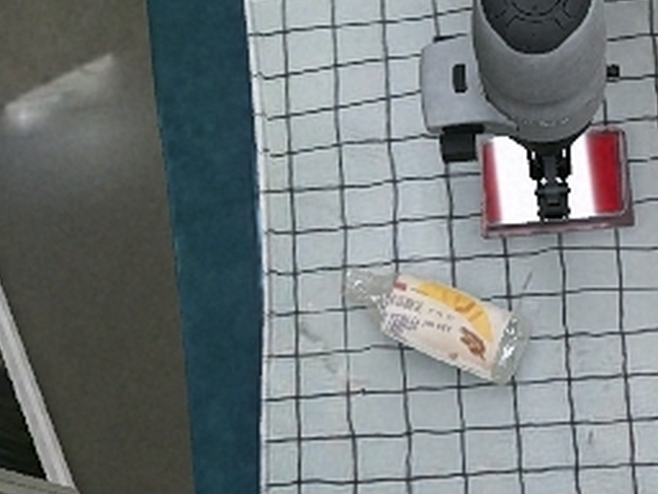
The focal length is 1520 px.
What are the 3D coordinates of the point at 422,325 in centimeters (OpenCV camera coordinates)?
(7.8, 6.5, 126.8)

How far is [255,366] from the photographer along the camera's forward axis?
134.6 centimetres

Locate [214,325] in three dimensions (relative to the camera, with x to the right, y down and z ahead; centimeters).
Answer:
(-10.3, 7.0, 136.1)

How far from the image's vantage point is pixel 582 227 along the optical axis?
132.0 cm

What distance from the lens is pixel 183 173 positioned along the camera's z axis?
140.0 centimetres

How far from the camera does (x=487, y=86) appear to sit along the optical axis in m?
1.05

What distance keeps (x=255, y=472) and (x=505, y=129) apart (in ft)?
1.37

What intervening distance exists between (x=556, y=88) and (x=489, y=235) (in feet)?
1.19

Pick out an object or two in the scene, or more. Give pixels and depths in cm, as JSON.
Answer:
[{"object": "clear plastic bottle", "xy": [453, 320], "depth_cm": 126.3}]

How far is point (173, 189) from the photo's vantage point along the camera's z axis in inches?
55.07

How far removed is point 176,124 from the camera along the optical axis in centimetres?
141.2

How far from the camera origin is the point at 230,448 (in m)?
1.33

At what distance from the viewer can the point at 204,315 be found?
1365 mm
